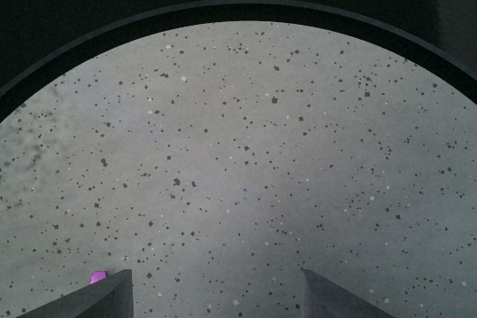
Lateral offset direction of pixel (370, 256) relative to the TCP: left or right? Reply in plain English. Relative to the gripper, pixel (370, 256) is on the right.
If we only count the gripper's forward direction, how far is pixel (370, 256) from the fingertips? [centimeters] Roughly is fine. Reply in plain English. Projected onto the approach axis, the distance from the fingertips to pixel (370, 256) comes to 10 centimeters.
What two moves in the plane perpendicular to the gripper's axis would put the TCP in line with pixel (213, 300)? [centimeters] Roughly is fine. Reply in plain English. The alignment correction needed for pixel (213, 300) in the tool frame is 1 centimeter left and 5 centimeters down.
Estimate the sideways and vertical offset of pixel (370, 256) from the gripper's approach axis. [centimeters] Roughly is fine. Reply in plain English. In the tool frame, pointing the fingers straight at pixel (370, 256) calls for a shift of 5 centimeters right and 3 centimeters down.
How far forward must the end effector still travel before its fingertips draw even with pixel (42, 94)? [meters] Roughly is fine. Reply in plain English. Along the gripper's pointing direction, pixel (42, 94) lies ahead of the fingertips by 0.13 meters.
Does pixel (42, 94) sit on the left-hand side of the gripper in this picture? Yes.
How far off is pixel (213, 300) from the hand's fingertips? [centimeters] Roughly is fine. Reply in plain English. Distance from the claw tips to pixel (213, 300) is estimated at 11 centimeters.
